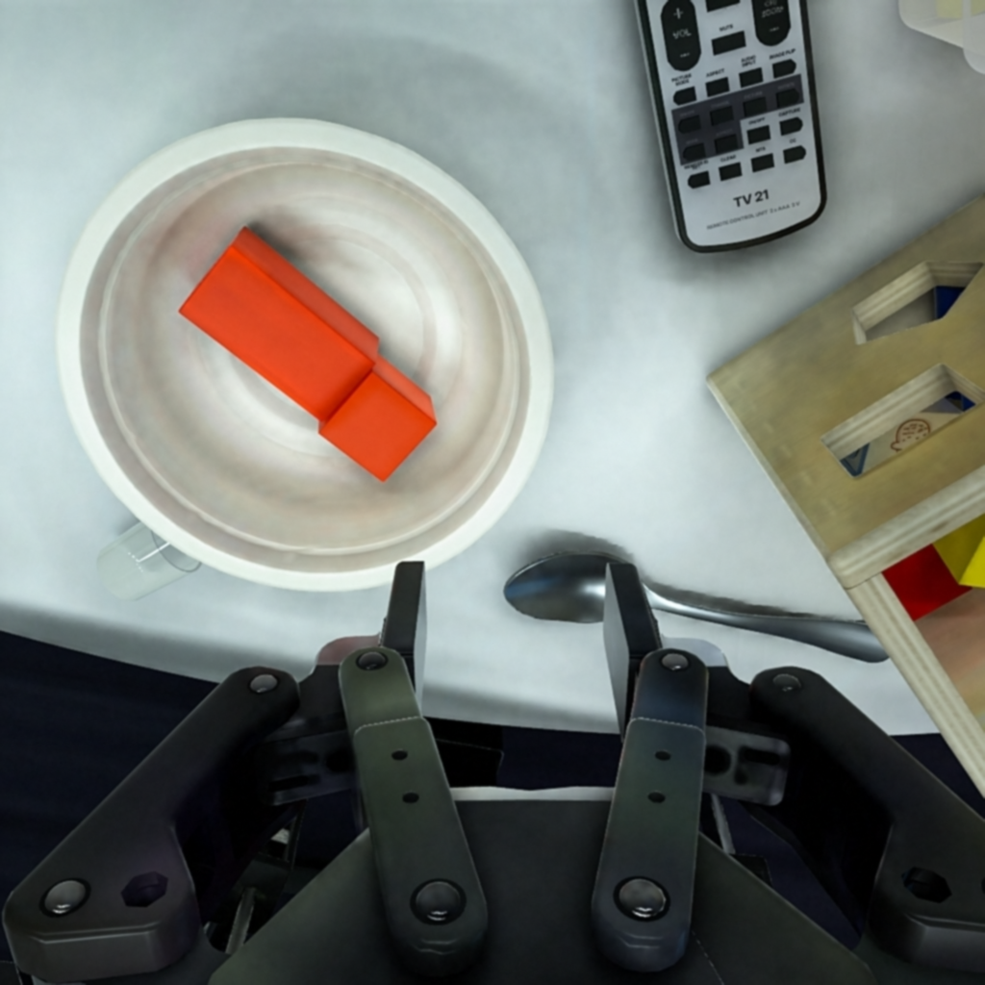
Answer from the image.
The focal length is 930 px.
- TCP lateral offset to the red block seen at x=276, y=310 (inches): 3 left
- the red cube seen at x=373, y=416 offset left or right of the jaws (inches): 2 left
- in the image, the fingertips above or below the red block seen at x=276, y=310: below
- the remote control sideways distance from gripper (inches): 3 right
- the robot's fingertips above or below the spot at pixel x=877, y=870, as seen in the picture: above
